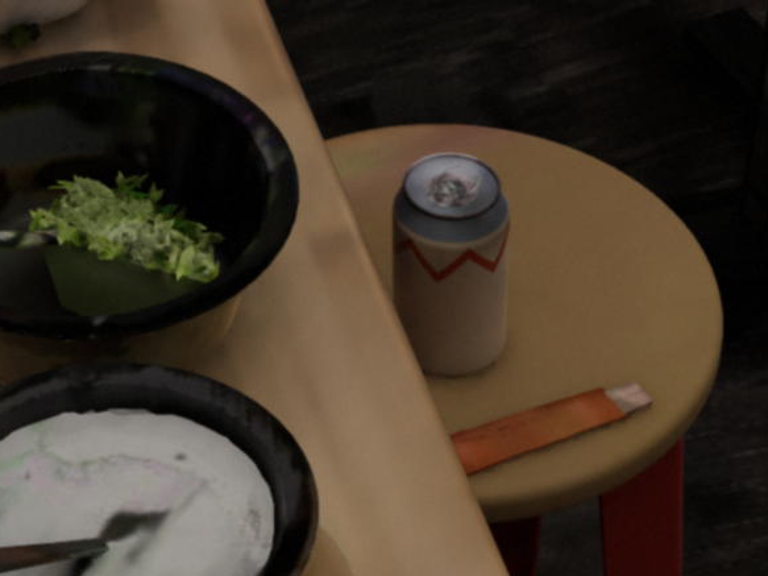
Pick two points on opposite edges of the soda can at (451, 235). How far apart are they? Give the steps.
Physical size ≈ 13.1 cm
Edges: (451, 152), (451, 375)
Apparent size = 375 − 152 = 223 px
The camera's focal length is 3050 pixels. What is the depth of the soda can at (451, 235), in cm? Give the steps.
Depth = focal length × physical size ÷ apparent size = 3050 × 13.1 ÷ 223 = 179.2 cm
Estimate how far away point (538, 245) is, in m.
1.85
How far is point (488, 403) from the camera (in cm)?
175.2
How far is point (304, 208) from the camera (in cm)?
142.2
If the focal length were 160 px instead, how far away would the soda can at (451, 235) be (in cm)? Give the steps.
Depth = focal length × physical size ÷ apparent size = 160 × 13.1 ÷ 223 = 9.4 cm
